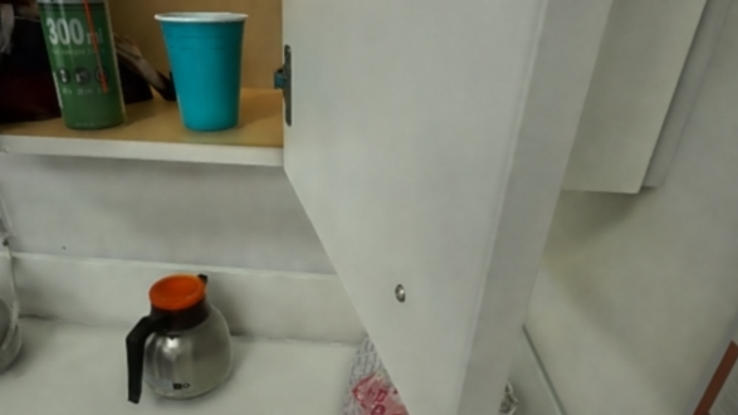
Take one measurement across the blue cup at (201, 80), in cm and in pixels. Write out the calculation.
True size: about 13.8 cm
Edge pixels: (201, 12), (201, 131)
Size in the image = 131 - 12 = 119 px
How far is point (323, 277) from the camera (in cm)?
88.7
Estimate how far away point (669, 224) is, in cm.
43.5
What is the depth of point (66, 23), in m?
0.467
